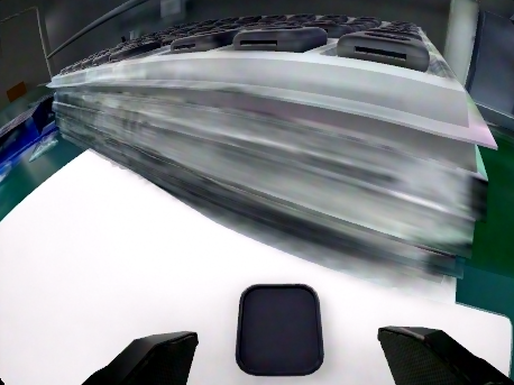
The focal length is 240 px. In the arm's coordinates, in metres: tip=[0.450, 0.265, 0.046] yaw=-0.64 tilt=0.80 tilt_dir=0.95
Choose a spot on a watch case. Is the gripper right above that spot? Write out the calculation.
Watch case: pixel (297, 345)
Spot straight below the gripper: (289, 354)
Gap right in the image ≈ 0.004 m
Gap up in the image ≈ 0.005 m
Image right, in the arm's axes = (cos(yaw), sin(yaw)) = (cos(-0.64), sin(-0.64)) = (0.802, -0.597)
Image up, in the arm's axes = (-sin(yaw), cos(yaw)) = (0.597, 0.802)
Move = gap right · image right + gap up · image up = 0.004 · (0.802, -0.597) + 0.005 · (0.597, 0.802) = (0.006, 0.002) m
Goal = tip + move = (0.450, 0.265) + (0.006, 0.002) = (0.456, 0.267) m
Length of the move = √(0.006² + 0.002²) = 0.006 m
Lined up (within 0.02 m)? 0.006 < 0.02, so yes
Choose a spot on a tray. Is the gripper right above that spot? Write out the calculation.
Tray: pixel (303, 177)
Spot straight below the gripper: (289, 354)
Gap right in the image ≈ 0.007 m
Gap up in the image ≈ 0.060 m
Image right, in the arm's axes = (cos(yaw), sin(yaw)) = (cos(-0.64), sin(-0.64)) = (0.802, -0.597)
Image up, in the arm's axes = (-sin(yaw), cos(yaw)) = (0.597, 0.802)
Move = gap right · image right + gap up · image up = 0.007 · (0.802, -0.597) + 0.060 · (0.597, 0.802) = (0.041, 0.044) m
Goal = tip + move = (0.450, 0.265) + (0.041, 0.044) = (0.491, 0.309) m
Length of the move = √(0.041² + 0.044²) = 0.060 m
Lined up (within 0.02 m)? 0.060 ≥ 0.02, so no
